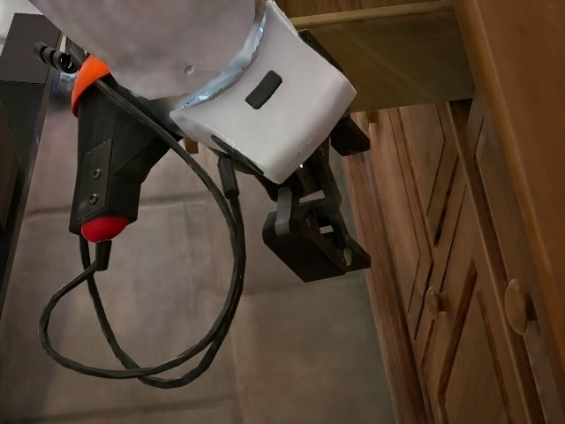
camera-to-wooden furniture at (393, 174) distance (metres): 1.6
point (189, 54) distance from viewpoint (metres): 0.7
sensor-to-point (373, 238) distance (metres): 1.7
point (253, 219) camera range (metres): 1.9
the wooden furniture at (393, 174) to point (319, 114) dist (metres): 0.9
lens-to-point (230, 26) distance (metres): 0.7
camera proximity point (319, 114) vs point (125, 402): point (319, 114)
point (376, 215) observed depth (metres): 1.7
